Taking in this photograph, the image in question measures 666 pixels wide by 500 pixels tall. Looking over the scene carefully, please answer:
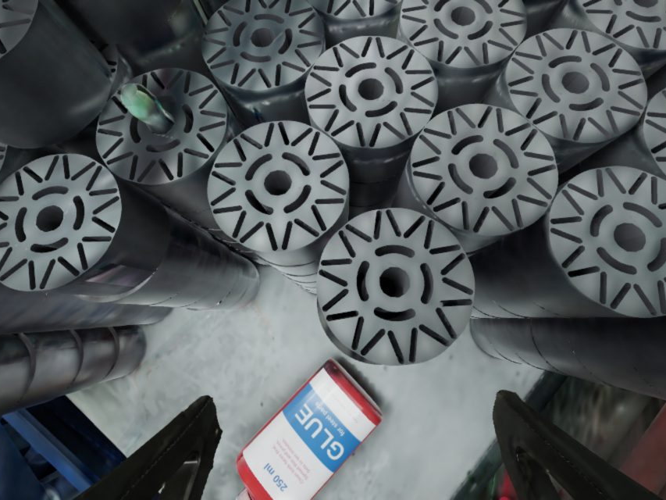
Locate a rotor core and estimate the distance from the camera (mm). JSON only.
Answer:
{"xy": [436, 270], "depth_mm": 131}

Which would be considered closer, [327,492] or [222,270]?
[222,270]

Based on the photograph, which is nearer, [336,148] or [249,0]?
[336,148]

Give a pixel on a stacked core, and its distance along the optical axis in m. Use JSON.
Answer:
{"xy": [181, 255], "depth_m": 0.201}

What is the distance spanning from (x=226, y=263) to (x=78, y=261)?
5.50 inches

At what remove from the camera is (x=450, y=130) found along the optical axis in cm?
14.8

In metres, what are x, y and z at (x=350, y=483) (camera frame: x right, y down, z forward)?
(0.022, 0.273, 0.325)

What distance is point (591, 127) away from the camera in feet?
0.473

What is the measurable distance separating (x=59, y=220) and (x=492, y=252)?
26.3cm

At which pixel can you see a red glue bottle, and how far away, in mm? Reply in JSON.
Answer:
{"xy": [289, 446], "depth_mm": 297}

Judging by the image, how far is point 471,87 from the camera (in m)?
0.172

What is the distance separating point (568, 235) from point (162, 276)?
236 mm

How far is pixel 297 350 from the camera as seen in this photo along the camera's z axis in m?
0.361

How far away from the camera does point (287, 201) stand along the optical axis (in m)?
0.144

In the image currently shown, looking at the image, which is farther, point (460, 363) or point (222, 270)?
point (460, 363)

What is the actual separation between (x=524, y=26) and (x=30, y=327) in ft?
1.333

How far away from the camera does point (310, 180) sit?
0.146 metres

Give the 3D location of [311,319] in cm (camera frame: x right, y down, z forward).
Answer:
(-2.7, 9.2, 36.8)

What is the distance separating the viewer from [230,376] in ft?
1.176

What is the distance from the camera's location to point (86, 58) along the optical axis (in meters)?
0.147
